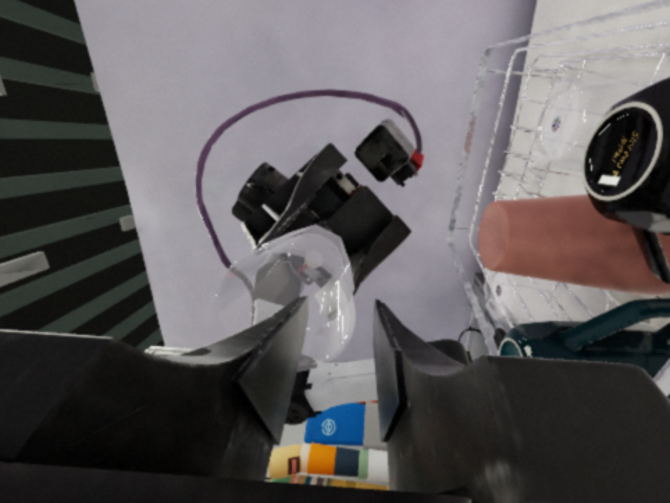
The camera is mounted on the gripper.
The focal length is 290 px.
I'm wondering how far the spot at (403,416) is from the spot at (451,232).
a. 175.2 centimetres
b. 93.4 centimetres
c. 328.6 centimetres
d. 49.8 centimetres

d. 49.8 centimetres

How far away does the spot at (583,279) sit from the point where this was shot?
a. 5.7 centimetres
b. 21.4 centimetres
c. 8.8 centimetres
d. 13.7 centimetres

b. 21.4 centimetres

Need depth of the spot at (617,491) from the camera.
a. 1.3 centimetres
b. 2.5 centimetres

b. 2.5 centimetres

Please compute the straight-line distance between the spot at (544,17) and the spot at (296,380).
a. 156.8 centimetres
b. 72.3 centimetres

b. 72.3 centimetres

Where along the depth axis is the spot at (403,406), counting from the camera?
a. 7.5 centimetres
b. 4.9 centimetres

a. 7.5 centimetres

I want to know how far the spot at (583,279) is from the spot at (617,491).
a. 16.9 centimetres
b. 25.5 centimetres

b. 25.5 centimetres

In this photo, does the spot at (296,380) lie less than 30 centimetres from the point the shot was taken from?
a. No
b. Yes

a. No

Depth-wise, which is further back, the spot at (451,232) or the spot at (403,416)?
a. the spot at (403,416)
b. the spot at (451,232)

b. the spot at (451,232)

